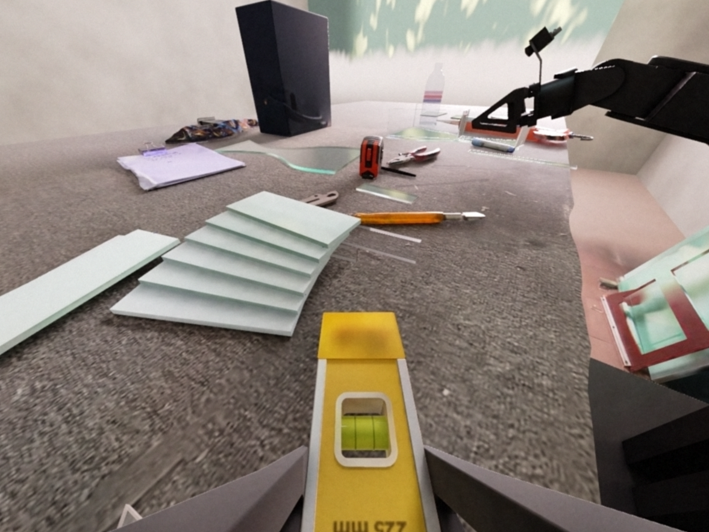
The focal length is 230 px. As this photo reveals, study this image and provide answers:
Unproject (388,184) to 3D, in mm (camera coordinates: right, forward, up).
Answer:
(60, 433, 149)

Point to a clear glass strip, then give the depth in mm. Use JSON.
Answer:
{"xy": [377, 238], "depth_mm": 249}

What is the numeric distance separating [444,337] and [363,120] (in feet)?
3.732

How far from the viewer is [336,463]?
76mm

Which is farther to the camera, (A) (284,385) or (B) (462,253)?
(B) (462,253)

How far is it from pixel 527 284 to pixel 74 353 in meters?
0.370

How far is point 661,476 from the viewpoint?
0.497 meters

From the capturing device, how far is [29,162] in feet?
1.693

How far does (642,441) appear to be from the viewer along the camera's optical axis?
1.687 ft

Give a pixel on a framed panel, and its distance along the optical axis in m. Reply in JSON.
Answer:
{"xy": [685, 255], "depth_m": 1.042}

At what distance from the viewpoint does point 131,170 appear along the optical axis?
0.456 metres

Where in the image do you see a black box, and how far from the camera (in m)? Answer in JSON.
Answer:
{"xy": [270, 48], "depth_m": 0.631}

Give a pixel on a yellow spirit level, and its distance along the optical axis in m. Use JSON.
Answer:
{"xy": [367, 488], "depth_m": 0.071}

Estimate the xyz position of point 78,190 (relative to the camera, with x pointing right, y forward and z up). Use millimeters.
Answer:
(-481, 388, 130)

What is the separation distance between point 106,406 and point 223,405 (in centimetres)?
6.9

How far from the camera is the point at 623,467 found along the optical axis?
0.522 meters

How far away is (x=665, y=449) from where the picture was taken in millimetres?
467

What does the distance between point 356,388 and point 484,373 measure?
107mm

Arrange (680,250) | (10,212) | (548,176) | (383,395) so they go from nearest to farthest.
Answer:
(383,395)
(10,212)
(548,176)
(680,250)

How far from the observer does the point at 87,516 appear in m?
0.098

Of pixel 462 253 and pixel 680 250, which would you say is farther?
pixel 680 250
